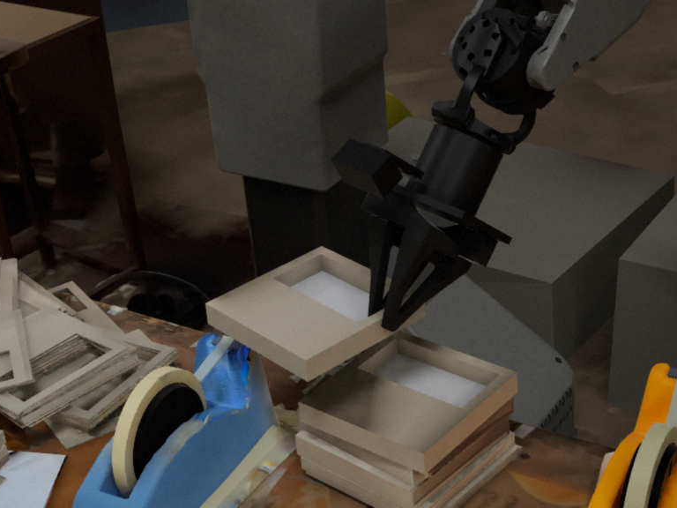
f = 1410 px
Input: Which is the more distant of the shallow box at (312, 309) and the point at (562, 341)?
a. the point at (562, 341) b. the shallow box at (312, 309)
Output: a
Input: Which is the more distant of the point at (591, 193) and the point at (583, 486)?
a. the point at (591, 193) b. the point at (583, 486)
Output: a
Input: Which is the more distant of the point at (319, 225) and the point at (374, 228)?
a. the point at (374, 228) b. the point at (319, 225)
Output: b
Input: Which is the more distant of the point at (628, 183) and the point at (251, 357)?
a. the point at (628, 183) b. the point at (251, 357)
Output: a
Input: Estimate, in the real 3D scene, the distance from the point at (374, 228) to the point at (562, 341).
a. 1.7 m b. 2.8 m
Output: a
